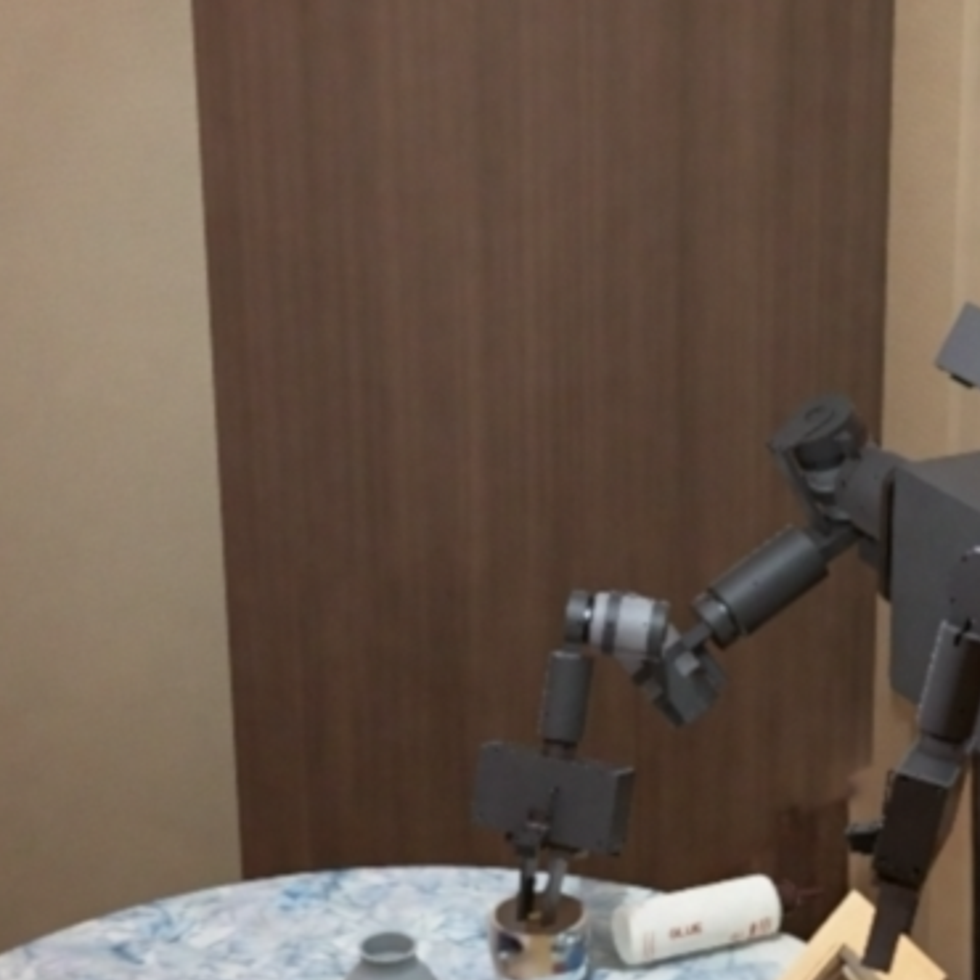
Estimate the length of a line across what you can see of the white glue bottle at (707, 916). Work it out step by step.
Real size ≈ 17.6 cm
Edge pixels: (614, 937), (778, 901)
Size in pixels = √((778 − 614)² + (937 − 901)²) = 168 px
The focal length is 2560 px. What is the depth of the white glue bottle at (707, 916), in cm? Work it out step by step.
Distance from the camera = focal length × real size / size in pixels = 2560 × 17.6 / 168 = 268.2 cm
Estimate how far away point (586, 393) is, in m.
3.212
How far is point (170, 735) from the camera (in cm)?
317.3
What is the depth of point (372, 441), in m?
3.144
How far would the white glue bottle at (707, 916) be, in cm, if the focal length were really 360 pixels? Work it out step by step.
Distance from the camera = focal length × real size / size in pixels = 360 × 17.6 / 168 = 37.7 cm
